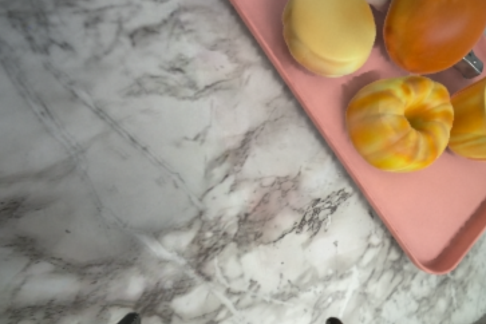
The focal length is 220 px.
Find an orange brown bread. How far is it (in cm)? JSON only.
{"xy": [449, 23], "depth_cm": 19.4}
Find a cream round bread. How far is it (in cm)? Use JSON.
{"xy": [336, 40], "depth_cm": 17.6}
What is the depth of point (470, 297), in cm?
23.1
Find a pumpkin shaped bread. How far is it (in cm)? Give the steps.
Location: (394, 114)
Edge pixels: (348, 132), (453, 117)
Size in the image = √((453 - 348)² + (132 - 117)²) = 106 px
True size ≈ 9.3 cm
Depth = focal length · true size / size in the image = 220 · 9.3 / 106 = 19.3 cm
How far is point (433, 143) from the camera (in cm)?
19.2
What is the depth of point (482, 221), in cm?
23.2
